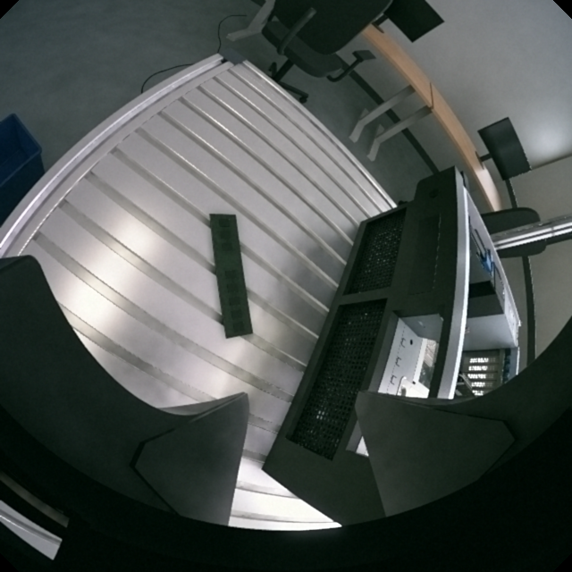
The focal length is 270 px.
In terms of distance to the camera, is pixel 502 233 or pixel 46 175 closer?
pixel 46 175

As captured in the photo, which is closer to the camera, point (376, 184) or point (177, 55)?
point (376, 184)

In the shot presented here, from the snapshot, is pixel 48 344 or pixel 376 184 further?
pixel 376 184

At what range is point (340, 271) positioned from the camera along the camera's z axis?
1.239ft

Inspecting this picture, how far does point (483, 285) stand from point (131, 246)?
1.659ft

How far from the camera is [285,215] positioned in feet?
1.139

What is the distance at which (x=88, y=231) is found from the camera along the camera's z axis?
0.663ft

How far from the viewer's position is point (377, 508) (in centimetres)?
14.2

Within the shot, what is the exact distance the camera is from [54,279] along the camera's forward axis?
17.8 centimetres

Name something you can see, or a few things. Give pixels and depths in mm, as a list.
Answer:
- green memory module (232, 313): 272 mm

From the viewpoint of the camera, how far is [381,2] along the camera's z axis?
1.966 feet

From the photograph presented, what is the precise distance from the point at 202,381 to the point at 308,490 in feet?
0.481

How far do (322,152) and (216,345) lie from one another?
0.339 metres

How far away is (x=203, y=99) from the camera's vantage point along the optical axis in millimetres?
292

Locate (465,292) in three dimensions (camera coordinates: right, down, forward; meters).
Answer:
(0.180, 0.007, 0.230)

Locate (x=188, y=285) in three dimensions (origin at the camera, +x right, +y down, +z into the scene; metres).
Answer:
(-0.096, 0.000, 0.253)

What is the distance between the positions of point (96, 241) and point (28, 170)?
0.933 m

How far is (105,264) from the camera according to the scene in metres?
0.209
